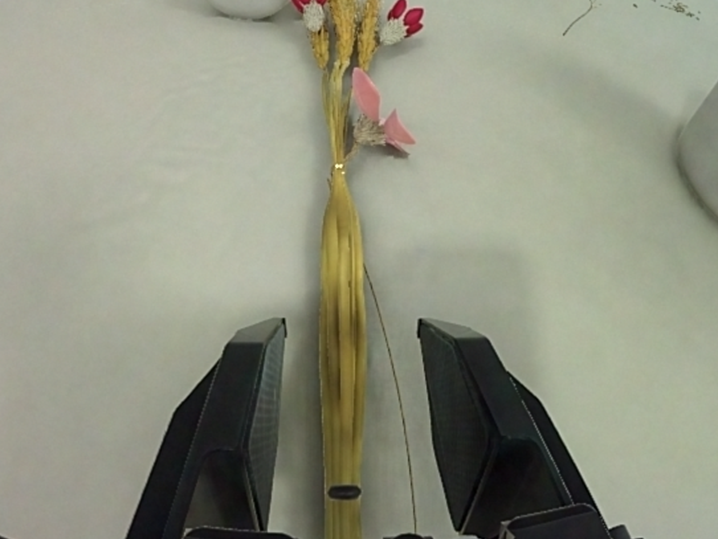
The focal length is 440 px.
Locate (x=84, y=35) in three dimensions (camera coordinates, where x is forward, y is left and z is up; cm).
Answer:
(23.3, 19.4, 16.5)

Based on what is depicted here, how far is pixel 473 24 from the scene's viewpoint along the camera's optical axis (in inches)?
10.00

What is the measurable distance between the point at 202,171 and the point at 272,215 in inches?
1.54

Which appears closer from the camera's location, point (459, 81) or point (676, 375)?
point (676, 375)

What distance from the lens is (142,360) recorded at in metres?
0.125

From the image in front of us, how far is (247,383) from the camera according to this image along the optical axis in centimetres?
6.6

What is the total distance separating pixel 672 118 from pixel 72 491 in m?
0.354

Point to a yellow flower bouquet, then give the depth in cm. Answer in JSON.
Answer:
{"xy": [351, 342], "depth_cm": 12.3}

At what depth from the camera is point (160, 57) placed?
21.4 cm

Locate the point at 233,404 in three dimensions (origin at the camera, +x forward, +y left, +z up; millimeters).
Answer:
(61, 18, -20)

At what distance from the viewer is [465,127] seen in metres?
0.193

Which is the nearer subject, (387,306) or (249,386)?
(249,386)

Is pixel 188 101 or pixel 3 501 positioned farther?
pixel 188 101

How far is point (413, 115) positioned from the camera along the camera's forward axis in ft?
0.639

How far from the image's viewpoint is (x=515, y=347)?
0.137 metres

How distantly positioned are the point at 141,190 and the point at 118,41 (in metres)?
0.149

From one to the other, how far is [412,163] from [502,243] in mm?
50

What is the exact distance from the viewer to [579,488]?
0.176ft
